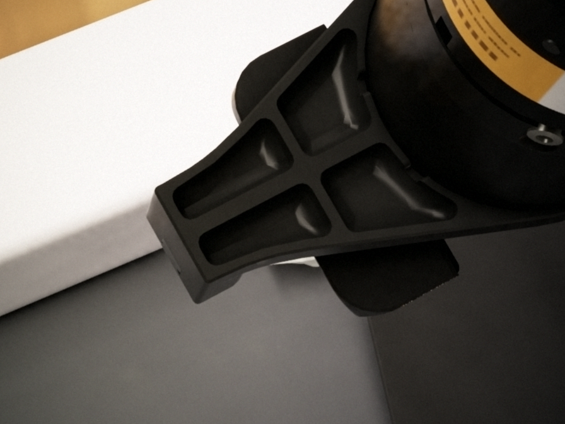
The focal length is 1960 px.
Operator: How far off is pixel (347, 7) from whoever took this picture? Answer in inches.
Robot: 14.3
Operator: How far into the scene is pixel (408, 160), counting from the camera? Answer in inches.
Robot: 14.1
Operator: How far does the camera sit from pixel (331, 43)? Answer in inches.
Robot: 14.3
Operator: Guess how far pixel (497, 377) is from the lens. Answer in inches.
Robot: 18.6
Operator: Which is further into the scene, pixel (477, 143) or pixel (97, 78)?
Robot: pixel (97, 78)
Operator: So how far away from us is pixel (183, 403) in this picture? Answer in inches.
Robot: 18.8
Operator: Find the distance between pixel (408, 160) and pixel (331, 43). Answer in inches.
Robot: 1.0
